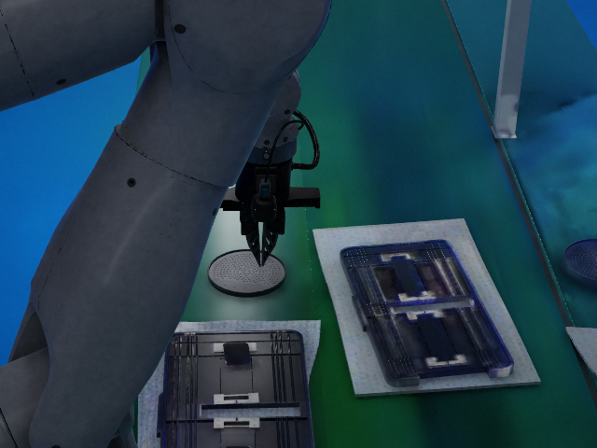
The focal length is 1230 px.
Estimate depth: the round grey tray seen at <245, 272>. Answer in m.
Roughly 1.58 meters
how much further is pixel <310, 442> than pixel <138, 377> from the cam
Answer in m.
Roughly 0.51 meters
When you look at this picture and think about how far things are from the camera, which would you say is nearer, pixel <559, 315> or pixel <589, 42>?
Pixel <559, 315>
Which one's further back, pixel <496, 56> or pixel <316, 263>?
Pixel <496, 56>
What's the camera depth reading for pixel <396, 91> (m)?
Roughly 2.06 meters
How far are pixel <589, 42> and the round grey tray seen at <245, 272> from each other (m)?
Roughly 0.98 meters
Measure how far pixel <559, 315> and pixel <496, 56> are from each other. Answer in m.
Roughly 0.77 meters
